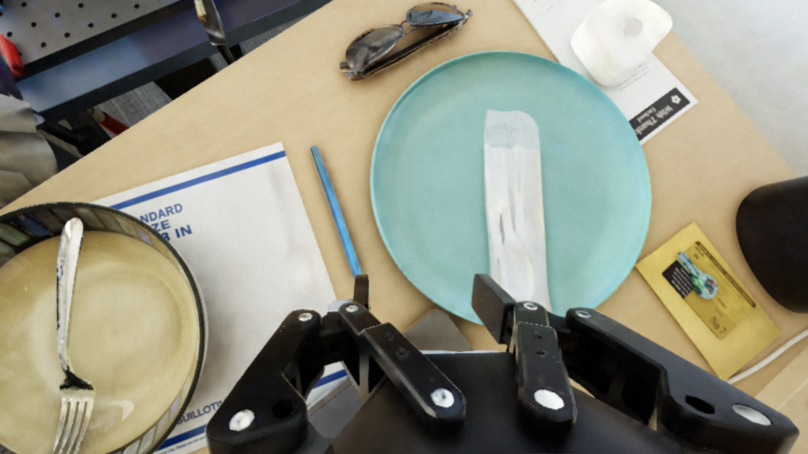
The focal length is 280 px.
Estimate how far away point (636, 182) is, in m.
0.275
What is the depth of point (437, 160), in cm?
27.9
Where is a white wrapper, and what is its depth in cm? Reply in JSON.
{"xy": [514, 240], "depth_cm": 25.9}
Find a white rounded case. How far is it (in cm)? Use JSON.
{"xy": [643, 25], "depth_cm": 27.9}
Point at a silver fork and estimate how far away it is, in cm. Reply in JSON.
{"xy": [75, 393], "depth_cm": 21.1}
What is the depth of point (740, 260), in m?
0.287
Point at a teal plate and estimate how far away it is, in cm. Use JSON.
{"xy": [578, 186], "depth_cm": 28.3}
